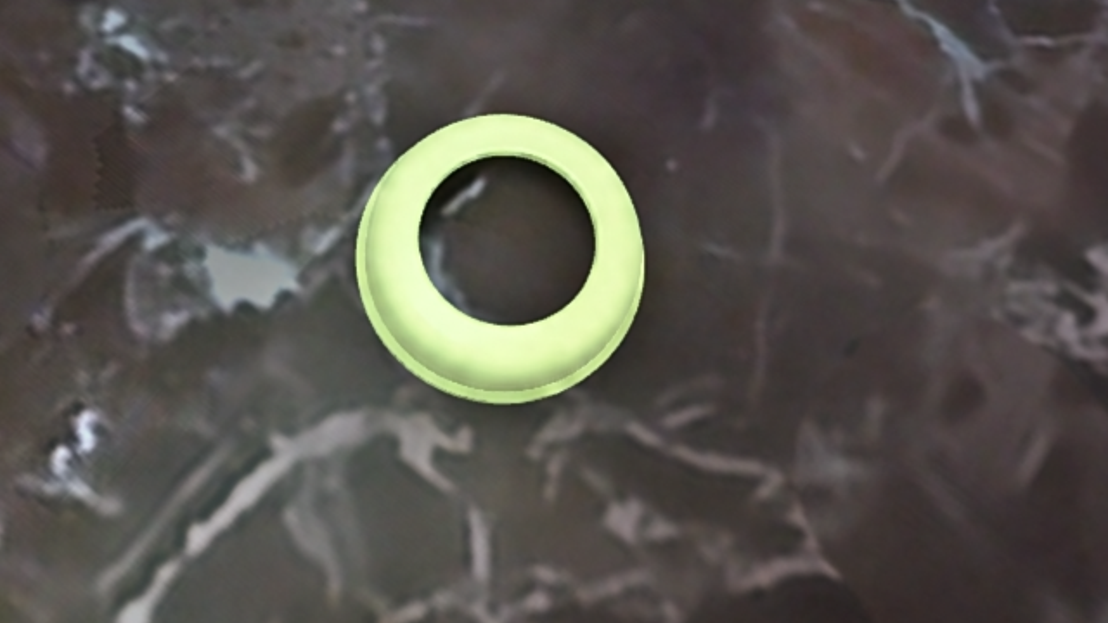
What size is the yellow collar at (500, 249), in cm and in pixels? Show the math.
Physical size ≈ 6.2 cm
Opposite edges: (500, 114), (500, 402)
Size in the image = 402 - 114 = 288 px
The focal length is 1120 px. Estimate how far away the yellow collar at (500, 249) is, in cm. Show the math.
Depth = focal length * physical size / size in the image = 1120 * 6.2 / 288 = 24.1 cm
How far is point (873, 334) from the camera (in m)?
0.250
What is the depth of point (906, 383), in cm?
24.7
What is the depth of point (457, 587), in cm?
22.9
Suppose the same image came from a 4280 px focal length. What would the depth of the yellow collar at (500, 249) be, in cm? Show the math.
Depth = focal length * physical size / size in the image = 4280 * 6.2 / 288 = 92.1 cm
